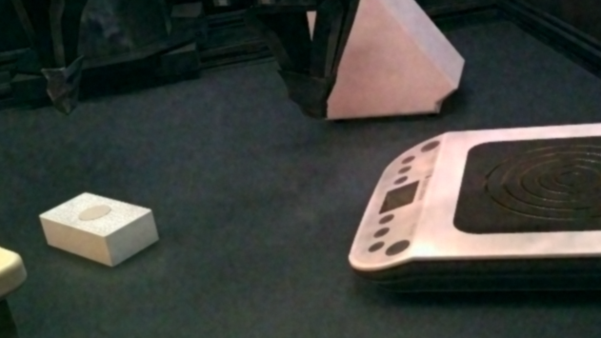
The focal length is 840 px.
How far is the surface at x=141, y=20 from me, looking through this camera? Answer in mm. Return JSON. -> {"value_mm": 867}
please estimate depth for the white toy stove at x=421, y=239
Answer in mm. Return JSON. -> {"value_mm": 399}
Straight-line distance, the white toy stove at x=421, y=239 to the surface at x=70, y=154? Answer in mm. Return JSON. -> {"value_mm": 398}
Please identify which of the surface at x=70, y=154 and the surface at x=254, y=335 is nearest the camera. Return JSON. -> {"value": "surface at x=254, y=335"}
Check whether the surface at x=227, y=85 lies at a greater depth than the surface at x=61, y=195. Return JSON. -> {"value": true}
